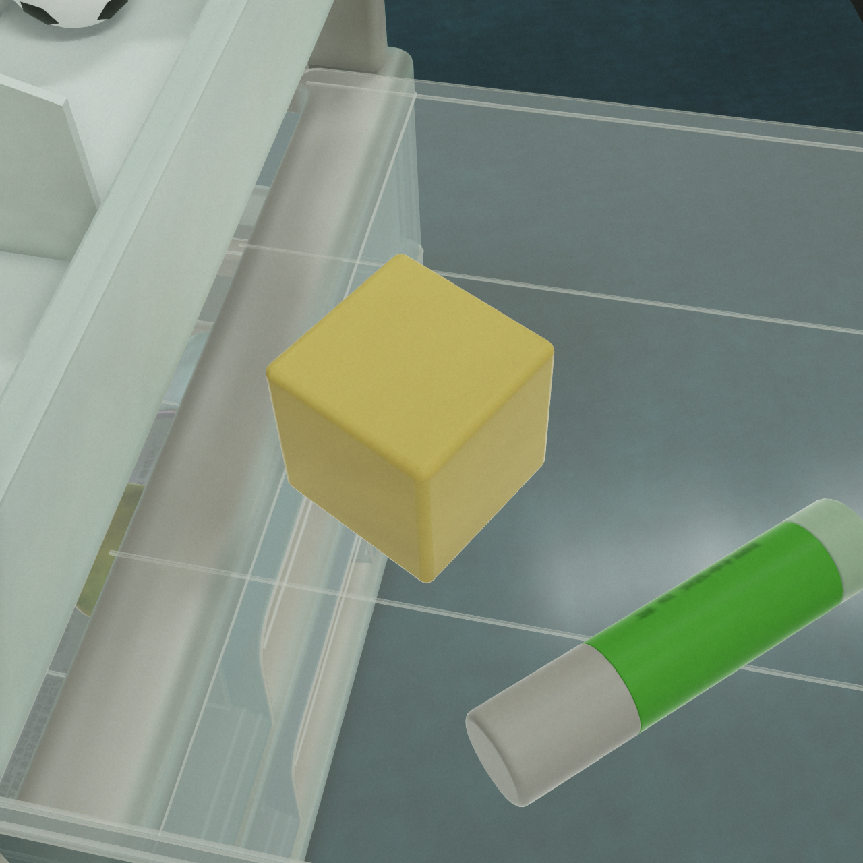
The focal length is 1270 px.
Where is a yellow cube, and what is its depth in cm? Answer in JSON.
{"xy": [406, 439], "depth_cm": 19.0}
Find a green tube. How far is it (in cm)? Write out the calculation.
Position in the image: (690, 645)
Edge pixels: (711, 565), (766, 651)
Span in the image = √((766 − 711)² + (651 − 565)²) = 102 px
Physical span ≈ 1.6 cm
Depth = focal length × physical span / span in the image = 1270 × 1.6 / 102 = 19.9 cm
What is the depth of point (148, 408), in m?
0.162
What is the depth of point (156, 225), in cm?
15.2
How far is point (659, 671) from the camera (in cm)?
18.7
